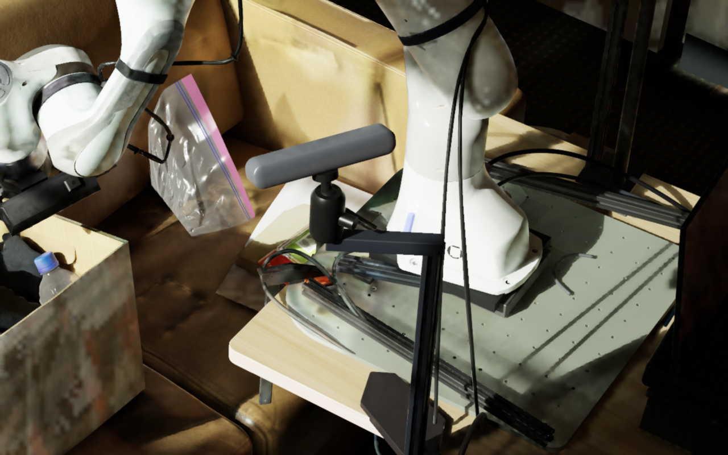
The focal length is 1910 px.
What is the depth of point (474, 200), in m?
2.624
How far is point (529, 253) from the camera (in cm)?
269.6
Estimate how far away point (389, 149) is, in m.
2.166
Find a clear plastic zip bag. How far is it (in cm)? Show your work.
Location: (196, 160)
Edges: (150, 178), (225, 144)
Apparent size = sqrt((225 - 150)^2 + (178 - 144)^2) = 82 px
Actual size: about 14.0 cm
Distance from the camera = focal length * actual size / apparent size = 1910 * 14.0 / 82 = 326.1 cm
